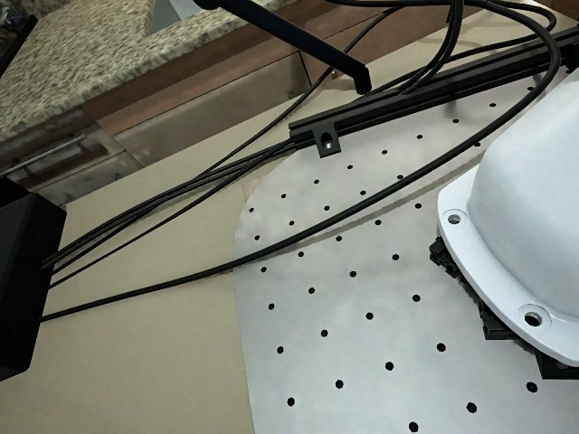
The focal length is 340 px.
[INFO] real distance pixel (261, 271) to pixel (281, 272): 2.3 centimetres
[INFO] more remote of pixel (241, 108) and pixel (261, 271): pixel (241, 108)
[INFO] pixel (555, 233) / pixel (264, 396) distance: 22.8 centimetres
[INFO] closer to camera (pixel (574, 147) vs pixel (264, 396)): pixel (574, 147)
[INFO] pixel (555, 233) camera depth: 16.4 centimetres
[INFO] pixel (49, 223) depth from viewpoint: 49.2 centimetres
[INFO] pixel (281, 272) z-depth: 32.6 centimetres
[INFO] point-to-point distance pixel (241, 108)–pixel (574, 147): 60.2 centimetres
